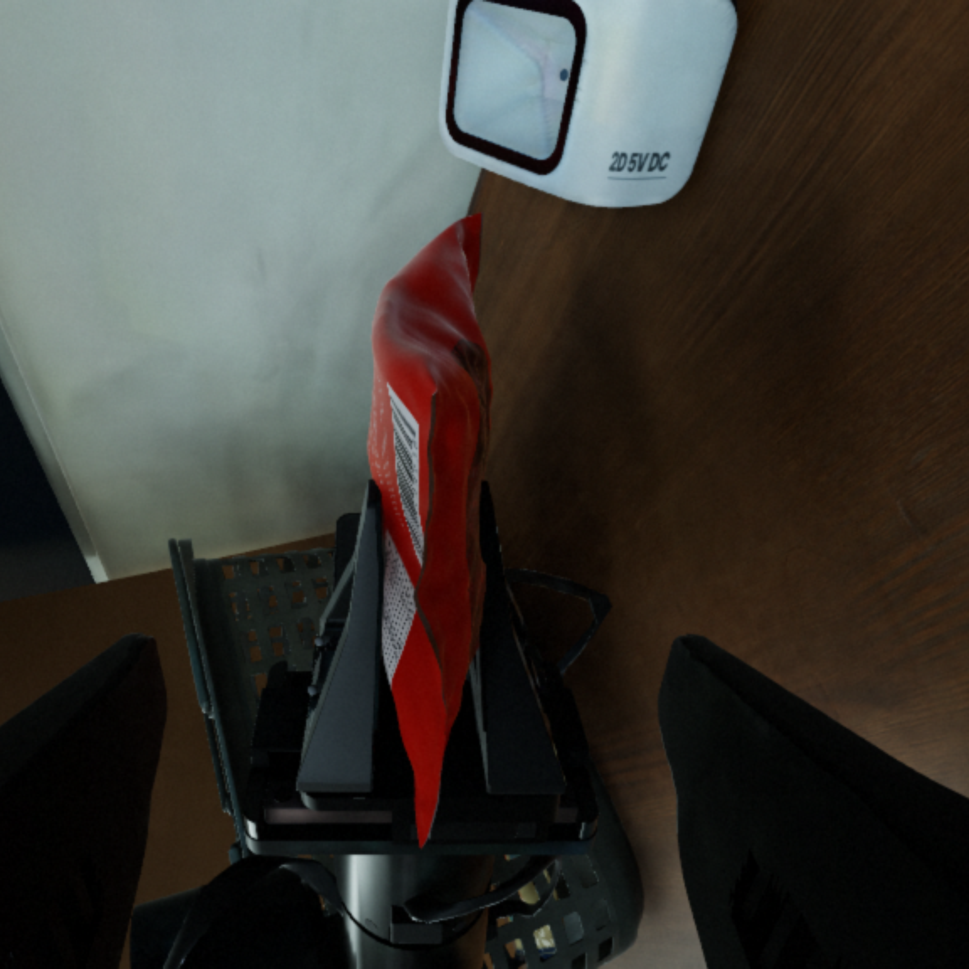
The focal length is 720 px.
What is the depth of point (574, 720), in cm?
22.2
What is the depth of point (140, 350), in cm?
60.4
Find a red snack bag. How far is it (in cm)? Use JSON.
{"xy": [426, 544], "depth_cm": 12.0}
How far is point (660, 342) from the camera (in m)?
0.398
